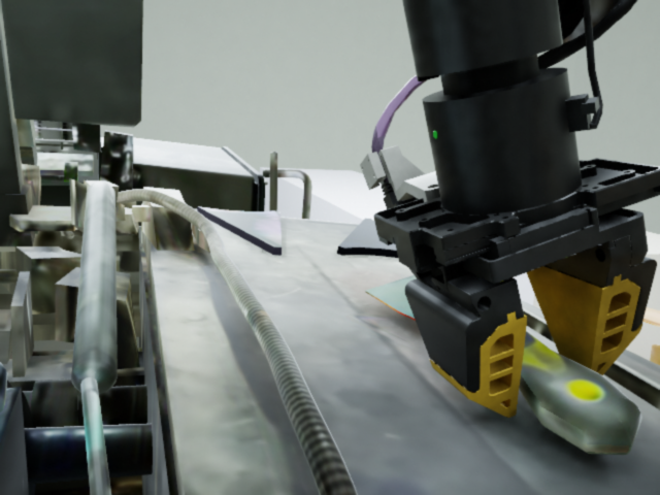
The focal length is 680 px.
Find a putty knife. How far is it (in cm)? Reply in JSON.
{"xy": [611, 428], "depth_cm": 25.6}
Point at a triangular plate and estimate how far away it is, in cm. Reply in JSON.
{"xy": [258, 234], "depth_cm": 56.8}
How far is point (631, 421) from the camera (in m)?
0.259
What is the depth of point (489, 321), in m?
0.258
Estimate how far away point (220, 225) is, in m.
0.615
